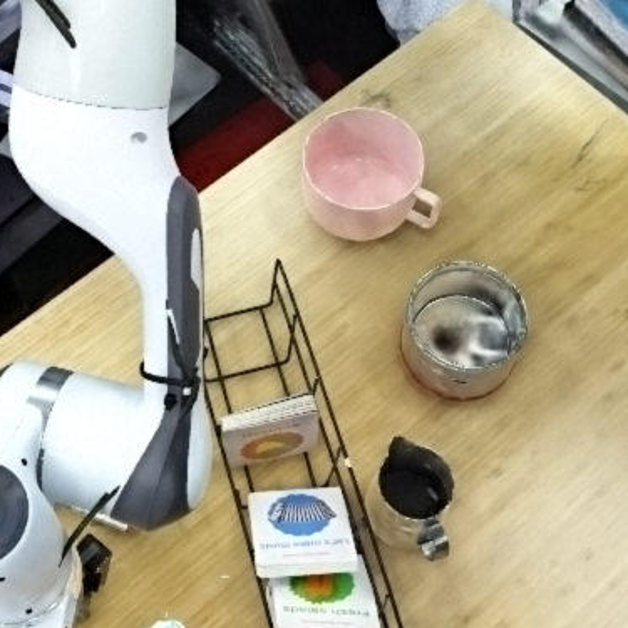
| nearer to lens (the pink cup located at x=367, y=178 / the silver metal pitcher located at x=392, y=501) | the silver metal pitcher |
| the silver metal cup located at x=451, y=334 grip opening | 0.11 m |
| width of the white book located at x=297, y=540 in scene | 0.09 m |
